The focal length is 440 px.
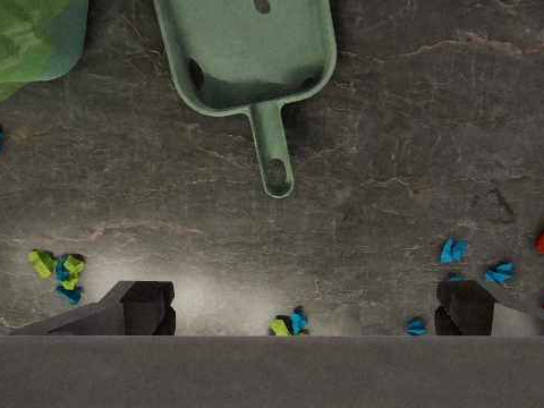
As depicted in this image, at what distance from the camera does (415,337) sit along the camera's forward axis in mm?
76

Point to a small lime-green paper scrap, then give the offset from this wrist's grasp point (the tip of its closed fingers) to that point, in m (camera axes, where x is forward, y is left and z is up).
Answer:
[40, 263], offset (0.309, 0.234, -0.029)

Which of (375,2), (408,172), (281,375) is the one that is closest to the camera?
(281,375)

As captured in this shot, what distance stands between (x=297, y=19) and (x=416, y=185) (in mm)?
188

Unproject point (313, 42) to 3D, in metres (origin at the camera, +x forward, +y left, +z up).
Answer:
(0.391, -0.037, 0.142)

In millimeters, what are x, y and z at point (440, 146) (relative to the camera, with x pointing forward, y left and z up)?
(415, -159, 54)

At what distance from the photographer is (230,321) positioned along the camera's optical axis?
1.525 feet

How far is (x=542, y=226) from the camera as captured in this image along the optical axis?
434 millimetres

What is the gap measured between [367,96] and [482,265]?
0.209m

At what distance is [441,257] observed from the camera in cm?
43.4

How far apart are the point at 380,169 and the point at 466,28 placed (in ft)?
0.471

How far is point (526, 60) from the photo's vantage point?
0.393 metres

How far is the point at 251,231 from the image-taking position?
1.439 feet

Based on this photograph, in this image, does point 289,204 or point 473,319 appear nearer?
point 473,319

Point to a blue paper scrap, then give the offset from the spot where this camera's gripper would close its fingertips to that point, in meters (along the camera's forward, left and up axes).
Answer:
(503,271), offset (0.306, -0.222, -0.039)

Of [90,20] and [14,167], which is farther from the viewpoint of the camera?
[14,167]

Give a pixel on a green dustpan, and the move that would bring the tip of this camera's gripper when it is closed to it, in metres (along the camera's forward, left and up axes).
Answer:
(288,53), offset (0.263, -0.005, 0.162)

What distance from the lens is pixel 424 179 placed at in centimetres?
42.3

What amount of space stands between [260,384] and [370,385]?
0.051 feet

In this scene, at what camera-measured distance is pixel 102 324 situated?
107mm
